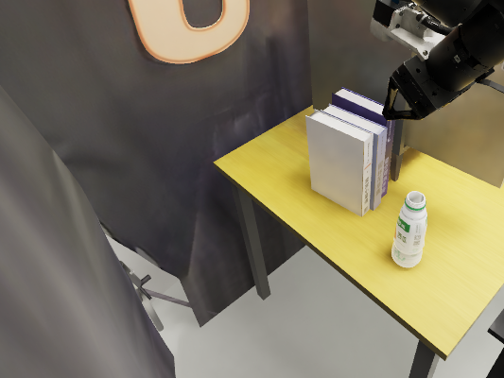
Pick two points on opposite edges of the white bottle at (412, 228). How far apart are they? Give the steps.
True size ≈ 6.0 cm
Edge pixels: (395, 226), (425, 231)
Apparent size = √((425 - 395)² + (231 - 226)²) = 30 px
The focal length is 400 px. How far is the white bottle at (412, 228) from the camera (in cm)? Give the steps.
Depth = focal length · true size / apparent size = 400 · 6.0 / 30 = 80.0 cm
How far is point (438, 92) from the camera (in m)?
0.446
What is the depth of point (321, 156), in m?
0.993
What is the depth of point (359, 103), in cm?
94.7
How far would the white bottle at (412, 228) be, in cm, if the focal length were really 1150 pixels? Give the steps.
Depth = focal length · true size / apparent size = 1150 · 6.0 / 30 = 230.0 cm
